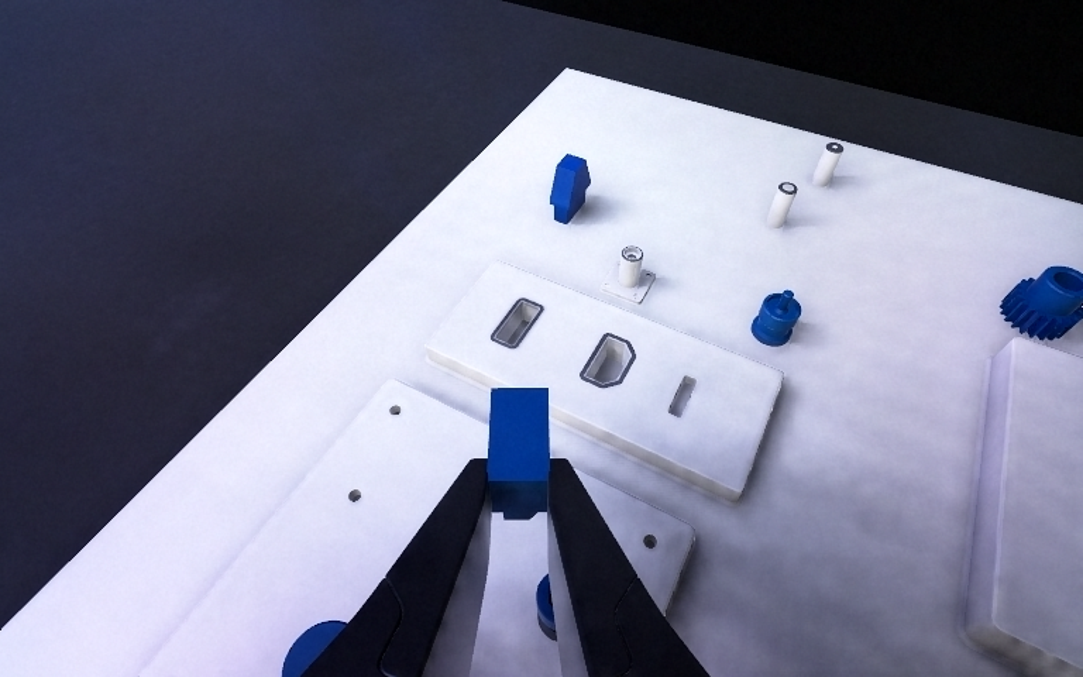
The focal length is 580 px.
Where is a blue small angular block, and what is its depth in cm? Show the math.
Location: (574, 169)
Endpoints: (563, 223), (576, 156)
Size in the image = √((576 - 563)² + (223 - 156)²) = 68 px
Physical size ≈ 2.9 cm
Distance = focal length × physical size / size in the image = 580 × 2.9 / 68 = 24.7 cm
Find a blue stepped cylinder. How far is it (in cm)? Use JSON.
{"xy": [774, 305], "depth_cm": 21.1}
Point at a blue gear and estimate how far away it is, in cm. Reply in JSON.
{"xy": [1059, 305], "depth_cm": 20.7}
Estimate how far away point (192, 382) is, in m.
0.219
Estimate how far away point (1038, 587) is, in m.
0.151
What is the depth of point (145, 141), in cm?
31.4
